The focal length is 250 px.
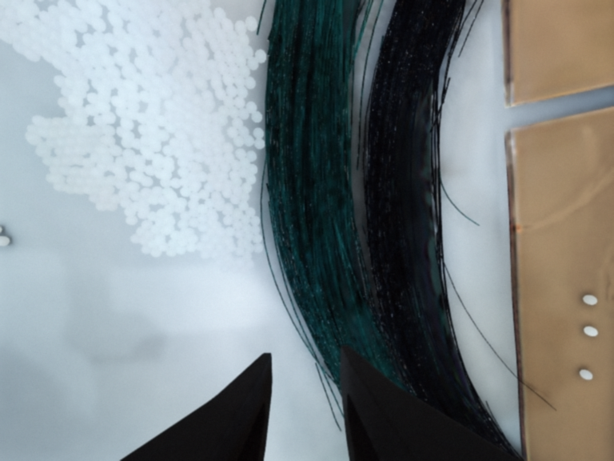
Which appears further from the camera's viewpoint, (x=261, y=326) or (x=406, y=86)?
(x=261, y=326)

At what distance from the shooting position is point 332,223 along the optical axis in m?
0.14

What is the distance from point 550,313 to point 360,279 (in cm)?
12.4

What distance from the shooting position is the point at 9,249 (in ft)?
0.48

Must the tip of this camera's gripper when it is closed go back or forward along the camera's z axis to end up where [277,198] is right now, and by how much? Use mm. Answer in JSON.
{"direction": "forward", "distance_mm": 51}

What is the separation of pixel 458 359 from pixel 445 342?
0.02 metres

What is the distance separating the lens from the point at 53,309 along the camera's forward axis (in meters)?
0.16

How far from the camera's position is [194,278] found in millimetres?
154

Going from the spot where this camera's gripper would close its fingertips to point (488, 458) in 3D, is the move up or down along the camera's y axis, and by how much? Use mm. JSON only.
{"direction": "up", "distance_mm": 18}

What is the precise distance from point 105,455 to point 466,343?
0.27 m

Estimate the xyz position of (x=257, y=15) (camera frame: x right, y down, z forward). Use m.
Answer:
(-0.025, -0.108, 0.124)

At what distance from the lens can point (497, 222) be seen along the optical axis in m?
0.15

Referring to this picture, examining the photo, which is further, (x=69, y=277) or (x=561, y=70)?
(x=69, y=277)

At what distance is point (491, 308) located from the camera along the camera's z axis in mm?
161

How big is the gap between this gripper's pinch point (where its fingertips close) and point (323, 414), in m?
0.12

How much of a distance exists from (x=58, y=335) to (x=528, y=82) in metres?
0.32

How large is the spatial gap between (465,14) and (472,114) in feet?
0.16

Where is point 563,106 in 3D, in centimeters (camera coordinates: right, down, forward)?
(14.1, -6.8, 13.5)

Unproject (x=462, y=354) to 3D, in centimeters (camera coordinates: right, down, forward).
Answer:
(10.6, 8.5, 16.9)

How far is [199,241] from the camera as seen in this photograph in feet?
0.49

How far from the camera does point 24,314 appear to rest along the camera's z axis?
15.7cm

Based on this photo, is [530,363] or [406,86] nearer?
[406,86]

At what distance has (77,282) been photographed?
15.3 cm

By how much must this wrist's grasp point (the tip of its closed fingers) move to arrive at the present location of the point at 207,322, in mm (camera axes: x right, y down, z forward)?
(-64, 12, 73)

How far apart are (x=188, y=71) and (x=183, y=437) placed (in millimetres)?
152
